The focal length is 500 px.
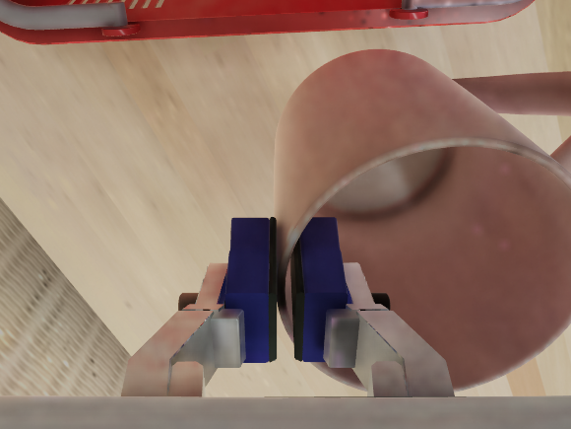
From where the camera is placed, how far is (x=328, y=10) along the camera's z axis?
242 millimetres

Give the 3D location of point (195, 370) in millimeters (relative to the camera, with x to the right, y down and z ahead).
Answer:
(-16, 28, 89)

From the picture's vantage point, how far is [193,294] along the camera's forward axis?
11.8 cm

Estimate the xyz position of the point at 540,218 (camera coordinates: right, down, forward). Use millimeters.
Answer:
(74, 1, 146)

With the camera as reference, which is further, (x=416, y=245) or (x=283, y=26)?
(x=283, y=26)

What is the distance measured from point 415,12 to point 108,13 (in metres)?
0.14

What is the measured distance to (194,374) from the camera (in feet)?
0.29

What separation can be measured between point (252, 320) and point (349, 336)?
0.02 meters

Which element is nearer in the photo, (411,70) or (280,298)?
(280,298)

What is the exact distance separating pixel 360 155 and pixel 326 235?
2.4cm

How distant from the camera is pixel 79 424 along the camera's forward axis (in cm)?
6.9

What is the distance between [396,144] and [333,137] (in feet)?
0.08

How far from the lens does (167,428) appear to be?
0.07 meters

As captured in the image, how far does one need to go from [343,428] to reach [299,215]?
0.06m

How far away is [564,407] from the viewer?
0.07m

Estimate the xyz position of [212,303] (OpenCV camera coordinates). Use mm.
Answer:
(-16, 19, 107)

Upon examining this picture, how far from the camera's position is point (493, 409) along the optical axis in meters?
0.07

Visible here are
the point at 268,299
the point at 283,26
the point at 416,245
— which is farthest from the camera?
the point at 283,26

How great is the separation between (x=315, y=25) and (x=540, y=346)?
0.572 feet

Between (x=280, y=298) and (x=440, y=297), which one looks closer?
(x=280, y=298)

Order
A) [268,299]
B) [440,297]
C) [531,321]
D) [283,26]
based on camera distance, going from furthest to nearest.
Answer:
[283,26] > [440,297] > [531,321] > [268,299]

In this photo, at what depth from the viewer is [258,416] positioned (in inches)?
2.78

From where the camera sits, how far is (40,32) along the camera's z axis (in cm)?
24.2
